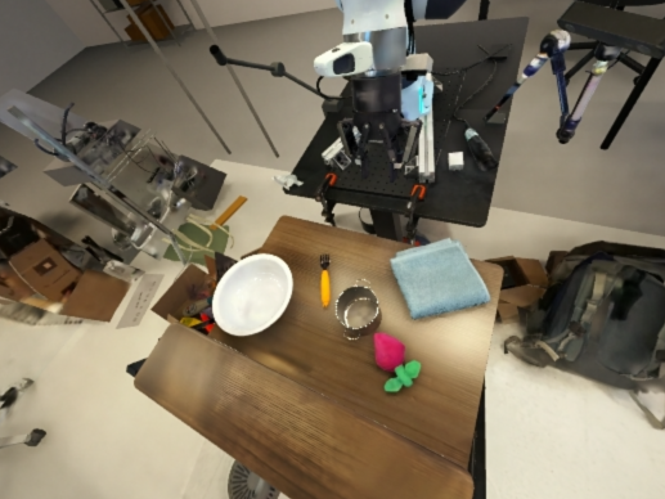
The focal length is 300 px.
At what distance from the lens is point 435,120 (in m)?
0.917

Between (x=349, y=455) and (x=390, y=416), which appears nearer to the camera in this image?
(x=349, y=455)

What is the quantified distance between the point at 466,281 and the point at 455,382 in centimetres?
20.4

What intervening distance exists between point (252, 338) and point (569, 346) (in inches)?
41.83

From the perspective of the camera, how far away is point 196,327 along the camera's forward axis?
761 mm

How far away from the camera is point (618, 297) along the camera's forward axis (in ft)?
2.968

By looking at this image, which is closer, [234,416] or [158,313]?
[234,416]

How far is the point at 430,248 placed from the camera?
72.1 cm

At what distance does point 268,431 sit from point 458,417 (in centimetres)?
34.1

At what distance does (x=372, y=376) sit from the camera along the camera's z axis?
0.644 m

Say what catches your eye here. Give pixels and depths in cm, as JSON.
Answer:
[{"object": "steel pot", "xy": [365, 318], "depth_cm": 70.8}, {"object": "light blue towel", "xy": [439, 263], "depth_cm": 70.0}, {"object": "pink plush toy", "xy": [389, 355], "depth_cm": 61.5}, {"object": "white basin", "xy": [239, 309], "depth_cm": 80.0}]

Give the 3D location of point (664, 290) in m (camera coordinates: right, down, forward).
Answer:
(0.967, 0.115, 0.870)

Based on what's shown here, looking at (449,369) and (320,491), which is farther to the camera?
(449,369)

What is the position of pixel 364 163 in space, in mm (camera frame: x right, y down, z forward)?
(58, -154, 529)

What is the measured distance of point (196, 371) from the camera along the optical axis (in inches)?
24.23

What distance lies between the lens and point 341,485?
46.2 cm

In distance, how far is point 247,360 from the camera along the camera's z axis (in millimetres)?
595

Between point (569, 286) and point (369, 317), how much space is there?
0.743 m
